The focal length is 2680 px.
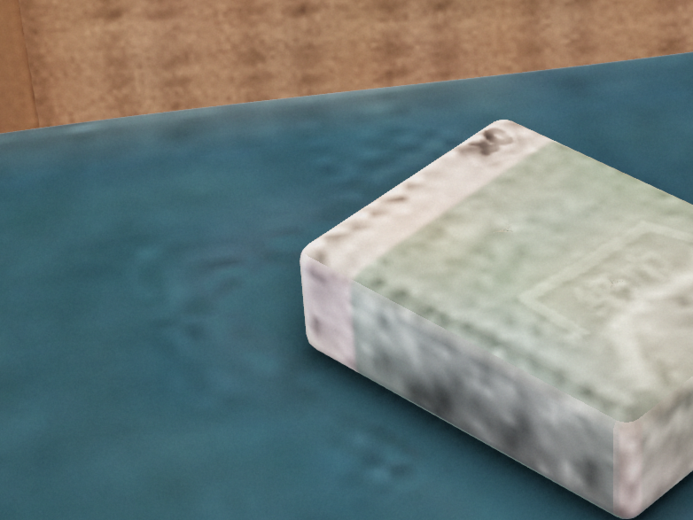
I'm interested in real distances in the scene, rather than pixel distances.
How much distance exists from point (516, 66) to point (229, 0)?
0.137 meters

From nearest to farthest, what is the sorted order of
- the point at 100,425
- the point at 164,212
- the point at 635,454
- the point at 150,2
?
the point at 635,454
the point at 100,425
the point at 164,212
the point at 150,2

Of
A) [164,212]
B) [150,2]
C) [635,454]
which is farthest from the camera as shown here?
[150,2]

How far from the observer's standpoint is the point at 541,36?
4.061 feet

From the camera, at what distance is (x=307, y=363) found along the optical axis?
1.535ft

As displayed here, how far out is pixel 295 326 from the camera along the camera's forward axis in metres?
0.476

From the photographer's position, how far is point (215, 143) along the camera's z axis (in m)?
0.524

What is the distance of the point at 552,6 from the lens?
1.228m

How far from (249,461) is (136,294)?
52mm

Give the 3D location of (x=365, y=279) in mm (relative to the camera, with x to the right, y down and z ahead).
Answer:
(3, 3, 449)

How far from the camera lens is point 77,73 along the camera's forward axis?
4.113 feet

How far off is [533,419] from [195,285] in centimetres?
8.3

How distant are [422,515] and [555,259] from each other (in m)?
0.050

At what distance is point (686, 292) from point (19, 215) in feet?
0.449

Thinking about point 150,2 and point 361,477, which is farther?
point 150,2

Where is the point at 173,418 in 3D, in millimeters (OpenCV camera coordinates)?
(-30, 27, 458)

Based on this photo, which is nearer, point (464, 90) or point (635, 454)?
point (635, 454)

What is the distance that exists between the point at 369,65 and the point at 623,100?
725 millimetres

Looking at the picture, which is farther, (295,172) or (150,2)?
(150,2)

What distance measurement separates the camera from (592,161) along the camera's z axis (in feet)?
1.550

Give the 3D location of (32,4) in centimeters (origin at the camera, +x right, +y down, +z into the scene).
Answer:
(-14.4, -11.7, 123.1)

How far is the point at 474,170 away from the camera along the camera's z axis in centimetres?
47.2

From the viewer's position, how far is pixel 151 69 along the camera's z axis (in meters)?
1.252
